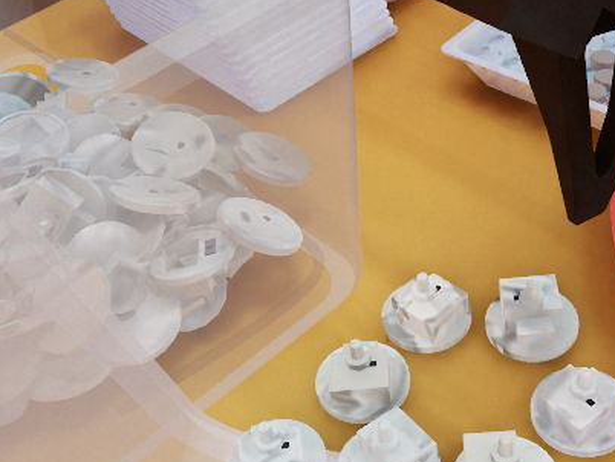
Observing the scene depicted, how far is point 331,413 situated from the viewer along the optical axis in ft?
0.99

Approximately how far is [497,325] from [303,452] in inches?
3.30

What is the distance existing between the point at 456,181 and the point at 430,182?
0.01 metres

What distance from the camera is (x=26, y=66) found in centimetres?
50.1

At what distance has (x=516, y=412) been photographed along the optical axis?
11.48 inches

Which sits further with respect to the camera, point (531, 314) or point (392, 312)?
point (392, 312)

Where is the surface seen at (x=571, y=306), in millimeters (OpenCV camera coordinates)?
(94, 27, 315)

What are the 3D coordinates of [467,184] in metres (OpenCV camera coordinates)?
(0.067, -0.020, 0.375)

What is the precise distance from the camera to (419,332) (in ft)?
1.03

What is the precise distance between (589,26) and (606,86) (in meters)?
0.24

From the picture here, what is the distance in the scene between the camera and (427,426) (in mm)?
294

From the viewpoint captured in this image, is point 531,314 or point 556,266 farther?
point 556,266

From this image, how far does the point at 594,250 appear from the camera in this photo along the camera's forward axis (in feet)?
1.10

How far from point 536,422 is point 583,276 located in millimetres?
70

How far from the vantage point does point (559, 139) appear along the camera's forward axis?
0.24 metres

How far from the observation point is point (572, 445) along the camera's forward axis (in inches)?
10.83
